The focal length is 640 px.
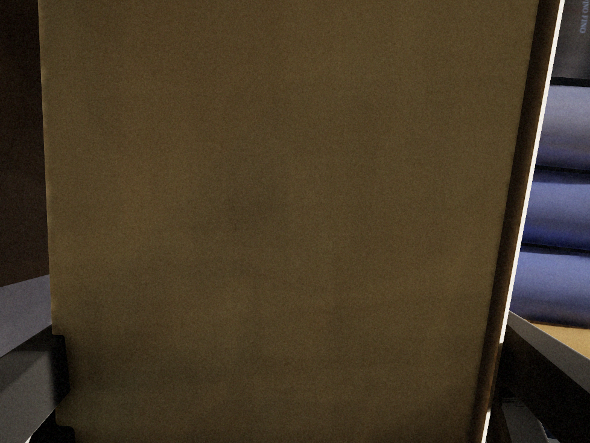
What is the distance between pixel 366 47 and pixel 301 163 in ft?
0.059

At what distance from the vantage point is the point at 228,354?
0.098m

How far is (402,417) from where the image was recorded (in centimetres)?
10.0

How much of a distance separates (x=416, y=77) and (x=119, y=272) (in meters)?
0.051

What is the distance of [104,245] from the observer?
9.4 cm

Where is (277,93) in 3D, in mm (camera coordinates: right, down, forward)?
(-2, -17, 87)

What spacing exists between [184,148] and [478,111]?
0.041 metres

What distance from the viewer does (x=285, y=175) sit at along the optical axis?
0.295 ft

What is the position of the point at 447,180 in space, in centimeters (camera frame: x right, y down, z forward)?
(2.2, -0.6, 9.0)

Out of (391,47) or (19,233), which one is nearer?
(391,47)

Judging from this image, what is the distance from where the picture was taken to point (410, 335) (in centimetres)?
9.6

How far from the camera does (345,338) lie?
9.7 cm

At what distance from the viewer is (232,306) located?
0.096m

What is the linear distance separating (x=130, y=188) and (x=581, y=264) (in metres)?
0.554

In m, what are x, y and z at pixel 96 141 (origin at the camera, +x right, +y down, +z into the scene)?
(-0.028, -0.011, 0.089)

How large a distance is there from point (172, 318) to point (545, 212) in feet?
1.734

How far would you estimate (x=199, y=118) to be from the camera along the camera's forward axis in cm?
8.8

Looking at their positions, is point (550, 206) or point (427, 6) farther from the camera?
point (550, 206)

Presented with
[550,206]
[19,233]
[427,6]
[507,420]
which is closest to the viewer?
[427,6]

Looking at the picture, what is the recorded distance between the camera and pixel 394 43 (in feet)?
0.278

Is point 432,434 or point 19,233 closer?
point 432,434

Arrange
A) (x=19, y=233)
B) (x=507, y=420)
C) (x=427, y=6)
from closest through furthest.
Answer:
(x=427, y=6), (x=507, y=420), (x=19, y=233)
